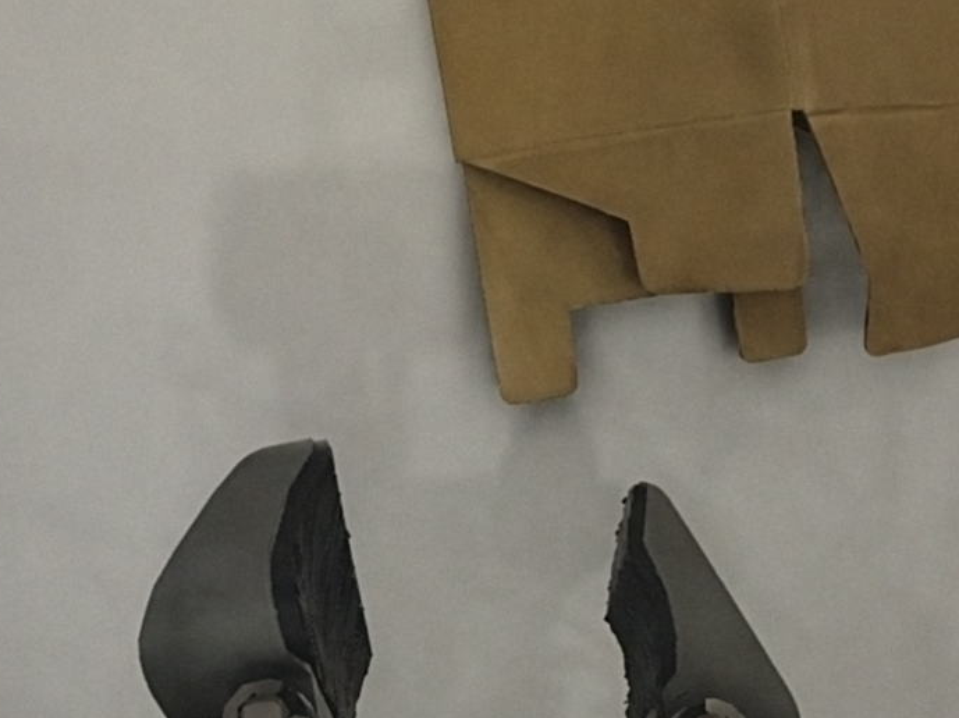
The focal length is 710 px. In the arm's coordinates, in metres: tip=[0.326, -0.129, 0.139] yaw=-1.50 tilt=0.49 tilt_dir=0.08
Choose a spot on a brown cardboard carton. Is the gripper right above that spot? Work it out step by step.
Brown cardboard carton: pixel (684, 84)
Where the gripper would land: (479, 391)
Offset right in the picture ≈ 0.040 m
Offset up in the picture ≈ 0.072 m
Picture right, in the arm's axes = (cos(yaw), sin(yaw)) = (cos(-1.50), sin(-1.50)) = (0.071, -0.997)
Picture up, in the arm's axes = (-sin(yaw), cos(yaw)) = (0.997, 0.071)
Move = offset right × picture right + offset up × picture up = 0.040 × (0.071, -0.997) + 0.072 × (0.997, 0.071) = (0.075, -0.035) m
New position = tip + move = (0.326, -0.129) + (0.075, -0.035) = (0.401, -0.164) m
Length of the move = √(0.075² + (-0.035)²) = 0.083 m
Lined up (within 0.02 m)? 0.083 ≥ 0.02, so no
